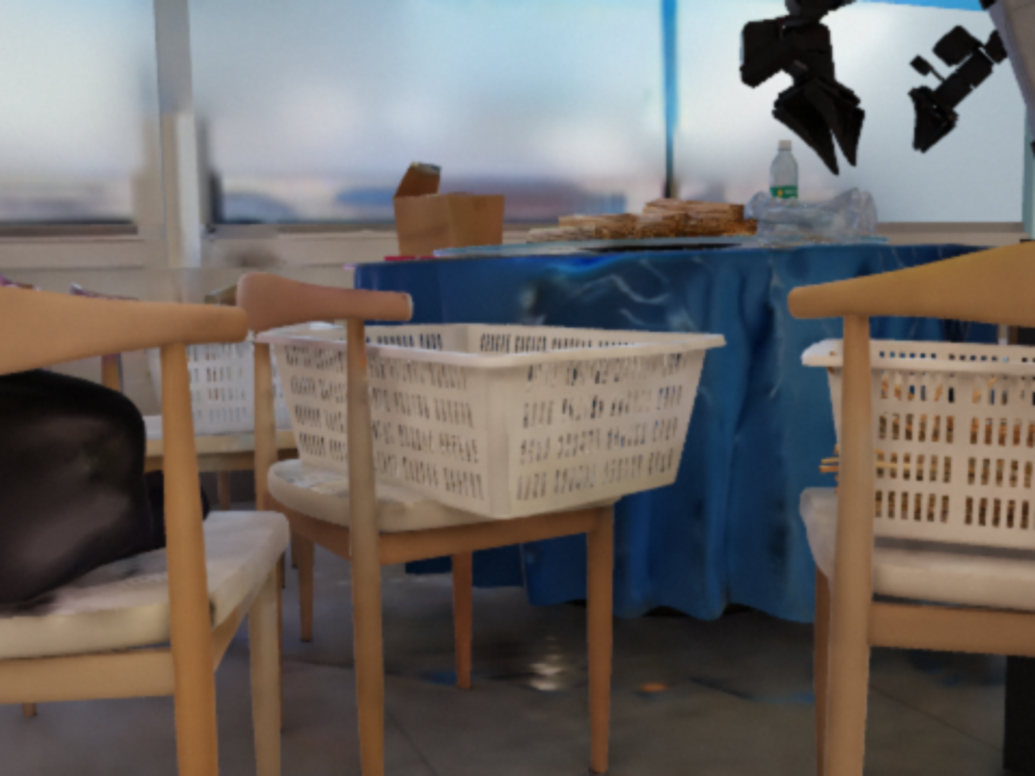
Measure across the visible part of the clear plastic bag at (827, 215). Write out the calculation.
Actual span ≈ 22.0 cm
Opposite edges: (743, 219), (877, 213)
Span in pixels = √((877 - 743)² + (219 - 213)²) = 134 px
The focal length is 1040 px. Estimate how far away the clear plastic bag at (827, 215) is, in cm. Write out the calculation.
Distance from the camera = focal length × actual span / span in pixels = 1040 × 22.0 / 134 = 170.7 cm
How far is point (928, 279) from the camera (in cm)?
89.2
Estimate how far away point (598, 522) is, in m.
1.442
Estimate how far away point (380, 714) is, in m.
1.313
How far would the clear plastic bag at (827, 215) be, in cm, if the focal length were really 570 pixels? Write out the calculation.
Distance from the camera = focal length × actual span / span in pixels = 570 × 22.0 / 134 = 93.6 cm
